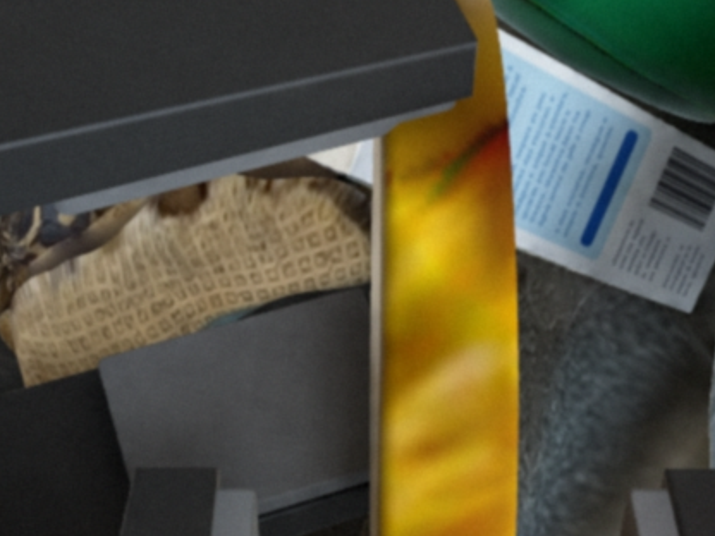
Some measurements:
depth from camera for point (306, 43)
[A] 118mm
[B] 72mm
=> [A] 118mm
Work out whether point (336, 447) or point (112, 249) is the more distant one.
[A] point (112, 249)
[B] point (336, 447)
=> [A] point (112, 249)
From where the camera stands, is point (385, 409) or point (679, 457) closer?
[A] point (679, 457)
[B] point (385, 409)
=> [B] point (385, 409)
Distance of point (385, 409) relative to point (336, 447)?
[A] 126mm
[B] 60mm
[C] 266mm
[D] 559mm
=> [B] 60mm
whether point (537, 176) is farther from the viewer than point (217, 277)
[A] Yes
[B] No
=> [B] No
